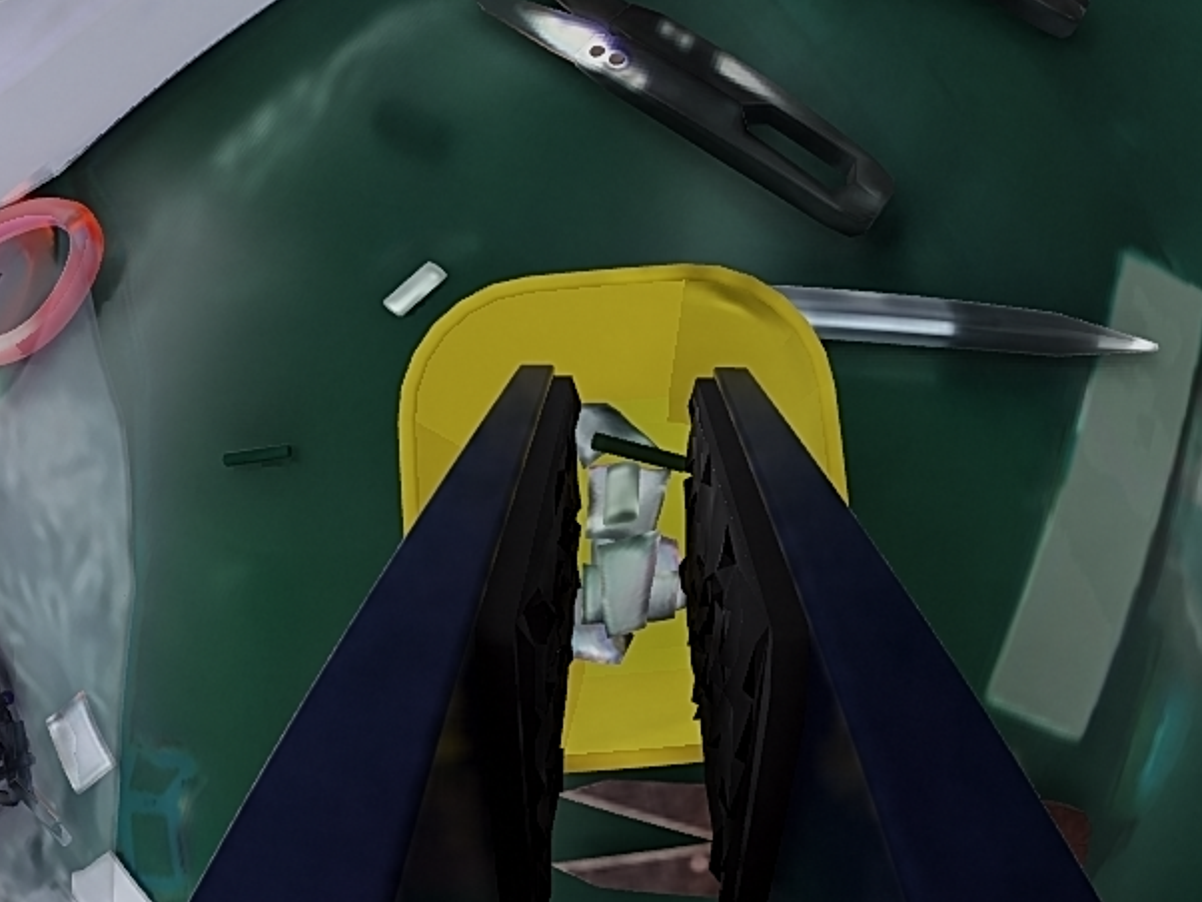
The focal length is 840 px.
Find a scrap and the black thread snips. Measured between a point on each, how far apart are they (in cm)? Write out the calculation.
Scrap: pixel (629, 609), depth ≈ 13.9 cm
Black thread snips: pixel (709, 92), depth ≈ 15.2 cm
Gap in the image plane ≈ 10.1 cm
Depth gap = 15.2 - 13.9 = 1.3 cm
Straight-line distance = √(gap in the image plane² + depth gap²) = √(10.1² + 1.3²) = 10.2 cm
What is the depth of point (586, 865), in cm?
14.3
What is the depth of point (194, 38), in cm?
16.1
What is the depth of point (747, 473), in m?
0.061
